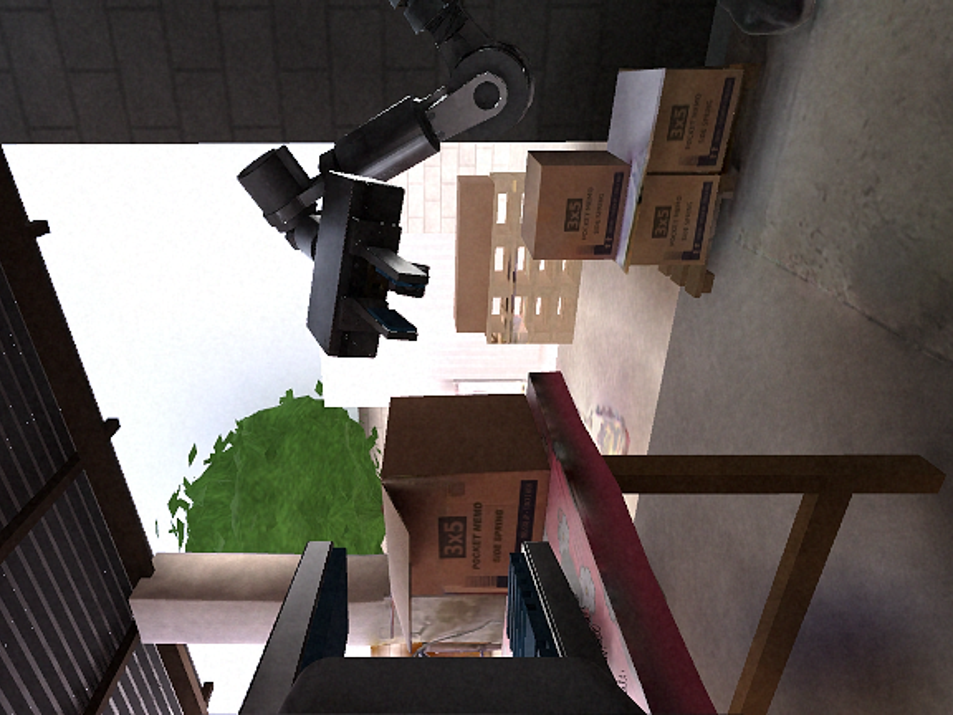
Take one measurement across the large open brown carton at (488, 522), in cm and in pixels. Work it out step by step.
True span ≈ 30.4 cm
Edges: (385, 525), (545, 521)
Span in the image = √((545 − 385)² + (525 − 521)²) = 160 px
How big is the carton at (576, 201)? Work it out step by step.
True span ≈ 39.1 cm
Edges: (576, 151), (576, 259)
Span in the image = 259 − 151 = 108 px
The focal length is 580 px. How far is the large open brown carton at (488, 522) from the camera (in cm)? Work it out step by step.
Distance = focal length × true span / span in the image = 580 × 30.4 / 160 = 110.2 cm
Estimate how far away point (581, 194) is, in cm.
192.5
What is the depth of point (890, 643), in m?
1.313
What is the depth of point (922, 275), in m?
1.229
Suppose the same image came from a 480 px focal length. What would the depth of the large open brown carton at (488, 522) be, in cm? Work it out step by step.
Distance = focal length × true span / span in the image = 480 × 30.4 / 160 = 91.2 cm
